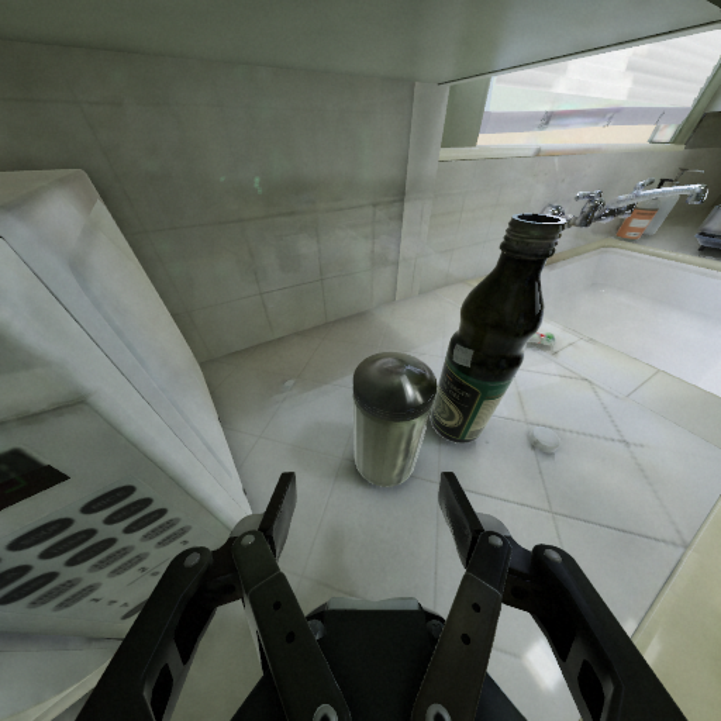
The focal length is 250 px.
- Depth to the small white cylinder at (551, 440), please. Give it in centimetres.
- 29.4 cm
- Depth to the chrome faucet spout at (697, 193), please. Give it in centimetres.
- 51.6 cm
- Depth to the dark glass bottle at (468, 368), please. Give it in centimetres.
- 22.8 cm
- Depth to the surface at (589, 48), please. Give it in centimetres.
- 23.4 cm
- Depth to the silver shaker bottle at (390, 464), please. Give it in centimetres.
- 23.0 cm
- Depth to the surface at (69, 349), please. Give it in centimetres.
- 7.1 cm
